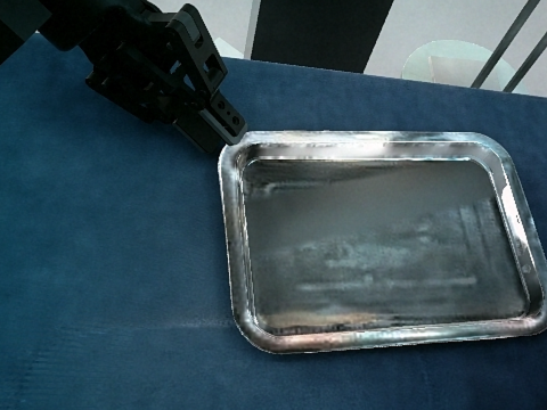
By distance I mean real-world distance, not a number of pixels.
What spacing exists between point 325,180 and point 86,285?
7.87 inches

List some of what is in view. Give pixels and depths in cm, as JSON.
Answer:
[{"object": "silver metal tray", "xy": [361, 232], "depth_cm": 48.5}]

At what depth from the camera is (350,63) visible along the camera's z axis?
74.6 centimetres

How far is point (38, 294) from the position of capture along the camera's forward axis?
1.400 ft

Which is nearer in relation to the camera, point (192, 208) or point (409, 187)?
point (192, 208)

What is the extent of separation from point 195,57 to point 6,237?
0.186 m

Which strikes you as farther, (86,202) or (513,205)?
(513,205)

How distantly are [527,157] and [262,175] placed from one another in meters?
0.245

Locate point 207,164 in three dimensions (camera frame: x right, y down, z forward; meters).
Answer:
(-0.052, -0.032, 0.496)

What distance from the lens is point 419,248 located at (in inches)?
19.15

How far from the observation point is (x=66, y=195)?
464 mm

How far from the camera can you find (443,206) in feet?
1.668

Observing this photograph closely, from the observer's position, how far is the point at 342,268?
46.7 centimetres

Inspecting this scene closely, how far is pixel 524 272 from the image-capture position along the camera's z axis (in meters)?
0.486

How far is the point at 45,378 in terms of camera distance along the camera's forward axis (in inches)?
15.82

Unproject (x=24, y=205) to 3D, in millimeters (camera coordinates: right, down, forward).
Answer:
(-180, 0, 456)

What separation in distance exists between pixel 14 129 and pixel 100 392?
0.216 m

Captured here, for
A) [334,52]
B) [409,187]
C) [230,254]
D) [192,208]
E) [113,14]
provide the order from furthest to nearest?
[334,52], [409,187], [192,208], [230,254], [113,14]
